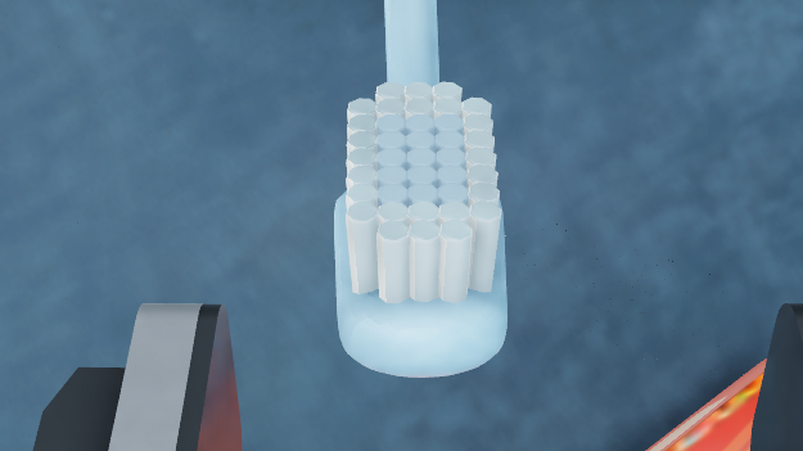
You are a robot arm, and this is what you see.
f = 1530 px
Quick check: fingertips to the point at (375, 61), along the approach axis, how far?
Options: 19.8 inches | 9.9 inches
9.9 inches
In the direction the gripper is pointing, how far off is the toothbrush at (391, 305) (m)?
0.007 metres
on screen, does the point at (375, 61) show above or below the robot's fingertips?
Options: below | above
above
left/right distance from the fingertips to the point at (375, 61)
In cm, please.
left 1.8 centimetres
